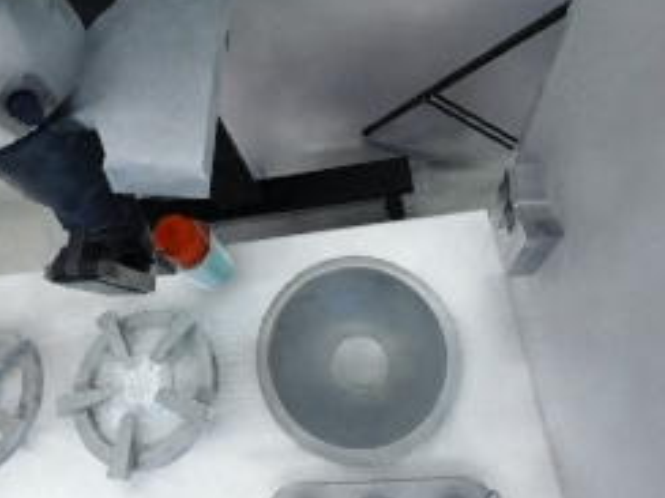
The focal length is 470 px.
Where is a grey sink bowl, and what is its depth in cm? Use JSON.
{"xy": [399, 371], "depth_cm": 42.5}
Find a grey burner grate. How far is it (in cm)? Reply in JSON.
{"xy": [1, 395], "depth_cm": 43.5}
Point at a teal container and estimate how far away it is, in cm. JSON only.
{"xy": [219, 262], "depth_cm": 40.4}
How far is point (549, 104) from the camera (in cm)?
24.8
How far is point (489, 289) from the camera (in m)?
0.382
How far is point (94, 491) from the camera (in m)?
0.389
